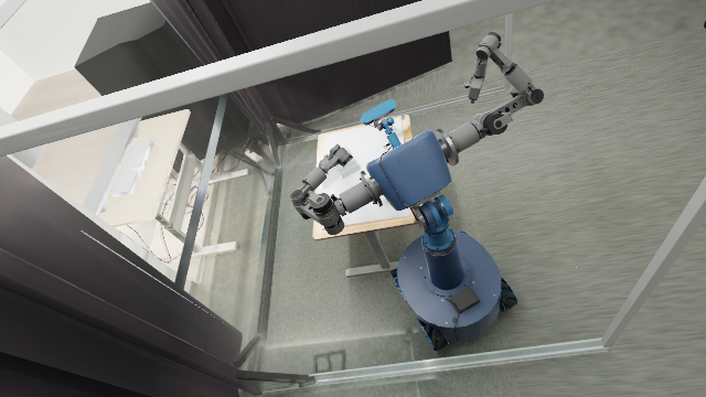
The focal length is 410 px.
distance camera pixel (481, 253)
7.2 ft

How far from pixel (444, 264) is pixel (421, 15)?
4.8 ft

Work out how far pixel (452, 247) is from the camera's viewpoint.
6.1 ft

